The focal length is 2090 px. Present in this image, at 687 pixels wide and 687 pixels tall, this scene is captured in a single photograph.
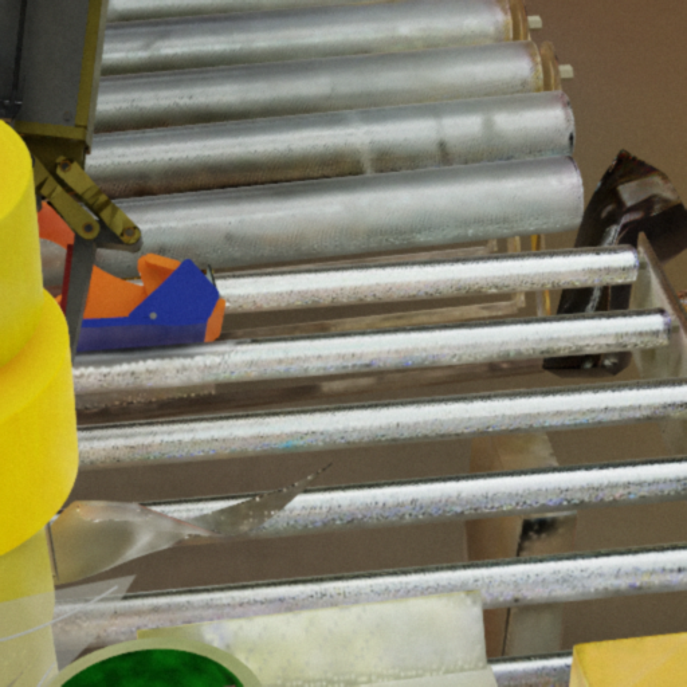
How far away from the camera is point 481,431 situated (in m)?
1.183

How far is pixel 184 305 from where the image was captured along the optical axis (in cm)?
120.0

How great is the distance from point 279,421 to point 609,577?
209mm

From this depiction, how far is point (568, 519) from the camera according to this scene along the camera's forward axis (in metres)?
1.292

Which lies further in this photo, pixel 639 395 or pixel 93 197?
pixel 639 395

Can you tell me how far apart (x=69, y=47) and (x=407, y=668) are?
0.380 m

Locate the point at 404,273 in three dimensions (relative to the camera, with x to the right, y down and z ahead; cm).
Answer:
(3.8, -4.3, 129.0)

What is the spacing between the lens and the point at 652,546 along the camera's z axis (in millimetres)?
1085

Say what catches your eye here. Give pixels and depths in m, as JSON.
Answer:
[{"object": "metal roller", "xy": [587, 483], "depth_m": 1.129}, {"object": "clear plastic wrap", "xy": [71, 537], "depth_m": 0.819}]

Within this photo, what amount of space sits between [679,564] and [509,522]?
25.1cm

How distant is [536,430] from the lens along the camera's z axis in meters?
1.190

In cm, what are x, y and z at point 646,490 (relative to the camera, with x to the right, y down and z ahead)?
(16.4, 8.0, 113.5)

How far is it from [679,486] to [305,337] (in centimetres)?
23.8

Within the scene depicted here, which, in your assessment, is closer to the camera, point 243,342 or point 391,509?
point 391,509

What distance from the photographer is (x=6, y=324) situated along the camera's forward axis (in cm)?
70.3

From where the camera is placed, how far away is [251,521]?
2.784ft

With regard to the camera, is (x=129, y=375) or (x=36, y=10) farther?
(x=129, y=375)

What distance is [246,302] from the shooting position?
1.277 m
